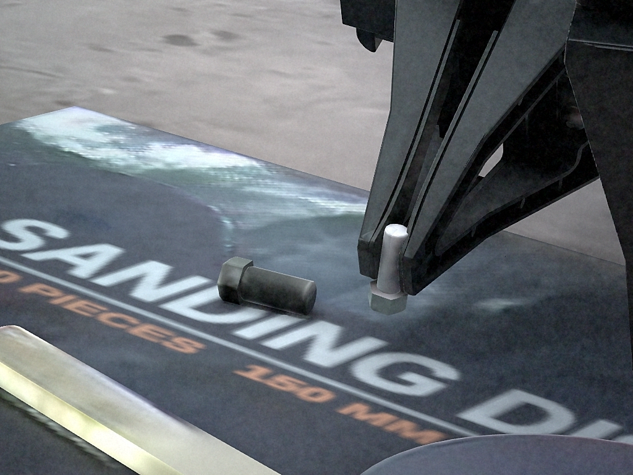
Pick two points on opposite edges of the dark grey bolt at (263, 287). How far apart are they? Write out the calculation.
True span ≈ 2.5 cm
Edge pixels: (218, 276), (315, 300)
Span in pixels = √((315 - 218)² + (300 - 276)²) = 100 px
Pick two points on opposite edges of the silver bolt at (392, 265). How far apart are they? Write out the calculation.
True span ≈ 2.2 cm
Edge pixels: (385, 314), (398, 224)
Span in pixels = √((398 - 385)² + (314 - 224)²) = 91 px
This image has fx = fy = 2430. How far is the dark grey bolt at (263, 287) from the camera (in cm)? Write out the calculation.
Distance from the camera = focal length × true span / span in pixels = 2430 × 2.5 / 100 = 60.8 cm
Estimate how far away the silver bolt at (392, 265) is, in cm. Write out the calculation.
Distance from the camera = focal length × true span / span in pixels = 2430 × 2.2 / 91 = 58.7 cm
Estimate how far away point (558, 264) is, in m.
0.663
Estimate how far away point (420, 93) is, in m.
0.583
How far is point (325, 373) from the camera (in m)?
0.577
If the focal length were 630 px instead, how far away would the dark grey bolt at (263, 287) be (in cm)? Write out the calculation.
Distance from the camera = focal length × true span / span in pixels = 630 × 2.5 / 100 = 15.8 cm
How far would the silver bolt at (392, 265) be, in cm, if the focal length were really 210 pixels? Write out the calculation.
Distance from the camera = focal length × true span / span in pixels = 210 × 2.2 / 91 = 5.1 cm
